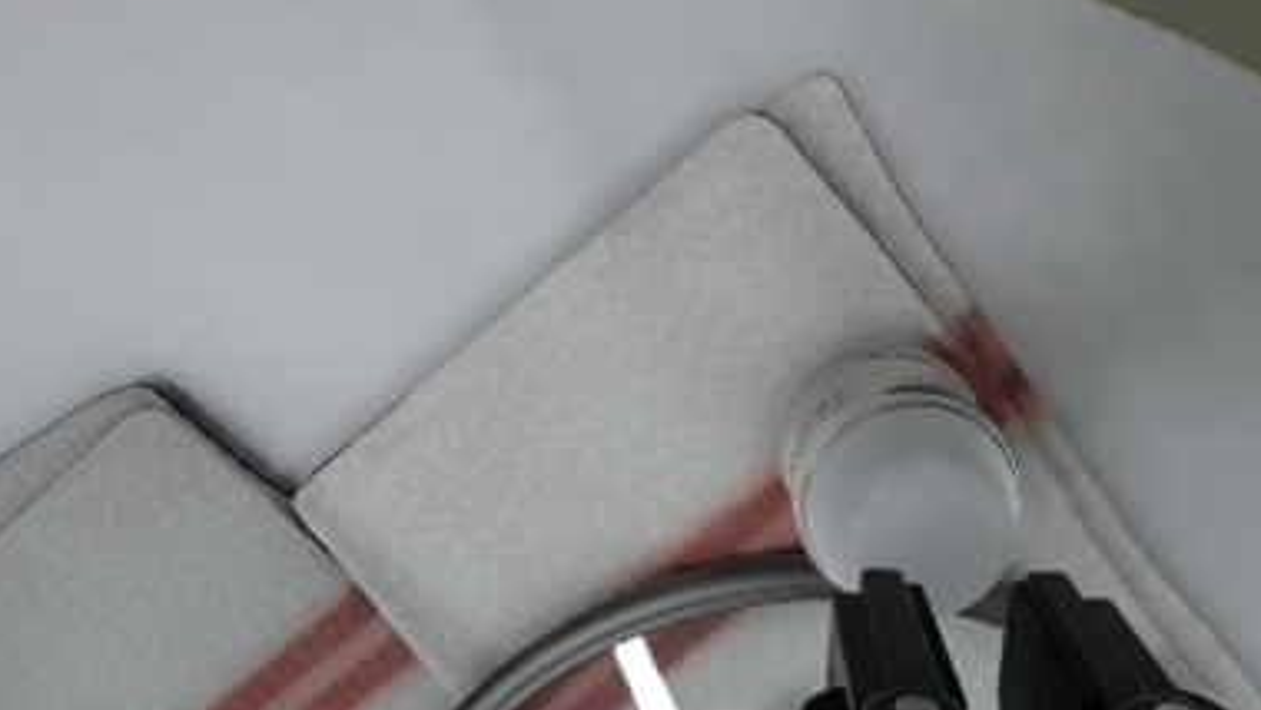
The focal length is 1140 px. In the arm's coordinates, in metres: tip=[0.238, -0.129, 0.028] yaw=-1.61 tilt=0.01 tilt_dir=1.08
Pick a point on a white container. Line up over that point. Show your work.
White container: pixel (844, 406)
Where the gripper would land: (922, 550)
Gap right in the image ~ -0.012 m
Gap up in the image ~ 0.019 m
Image right, in the arm's axes = (cos(yaw), sin(yaw)) = (cos(-1.61), sin(-1.61)) = (-0.039, -0.999)
Image up, in the arm's axes = (-sin(yaw), cos(yaw)) = (0.999, -0.039)
Move = gap right * image right + gap up * image up = -0.012 * (-0.039, -0.999) + 0.019 * (0.999, -0.039) = (0.019, 0.011) m
Target = tip + move = (0.238, -0.129) + (0.019, 0.011) = (0.257, -0.118) m
Distance to move = sqrt(0.019**2 + 0.011**2) = 0.022 m
Lined up before moving (within 0.02 m)? 0.022 >= 0.02, so no
